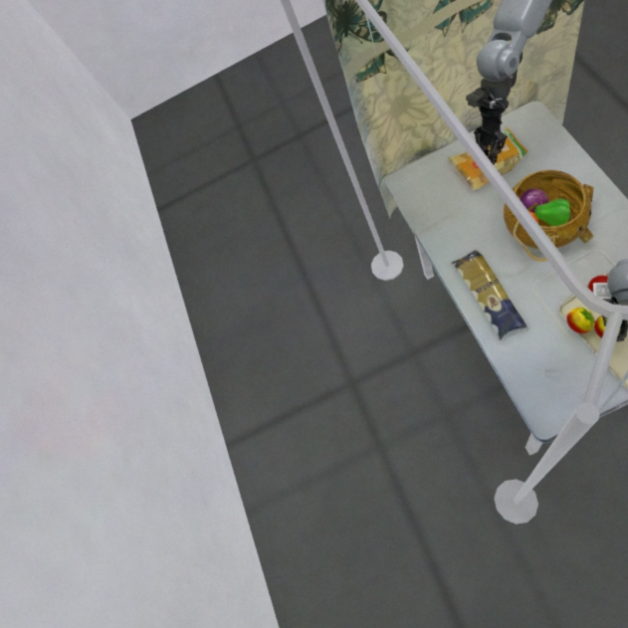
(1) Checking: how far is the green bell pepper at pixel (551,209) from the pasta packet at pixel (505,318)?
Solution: 0.36 m
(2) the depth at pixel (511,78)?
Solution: 1.27 m
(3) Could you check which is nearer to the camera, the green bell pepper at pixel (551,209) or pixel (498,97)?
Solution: pixel (498,97)
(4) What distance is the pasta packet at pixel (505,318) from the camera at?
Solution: 1.48 m
